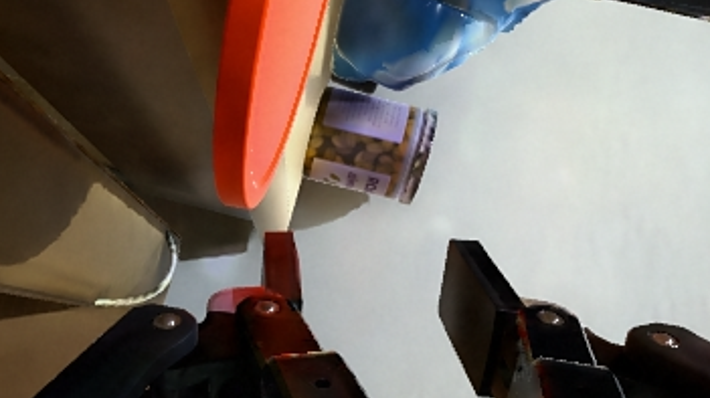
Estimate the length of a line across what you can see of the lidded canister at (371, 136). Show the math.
Actual size ≈ 8.2 cm
Endpoints: (358, 191), (381, 99)
Size in pixels = √((381 - 358)² + (191 - 99)²) = 95 px
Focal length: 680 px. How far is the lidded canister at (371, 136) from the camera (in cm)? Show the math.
Distance = focal length × actual size / size in pixels = 680 × 8.2 / 95 = 58.7 cm
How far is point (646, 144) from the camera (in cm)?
65.6
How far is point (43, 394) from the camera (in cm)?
9.8
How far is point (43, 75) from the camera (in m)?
0.35
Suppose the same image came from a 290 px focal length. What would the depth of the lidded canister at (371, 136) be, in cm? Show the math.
Distance = focal length × actual size / size in pixels = 290 × 8.2 / 95 = 25.0 cm
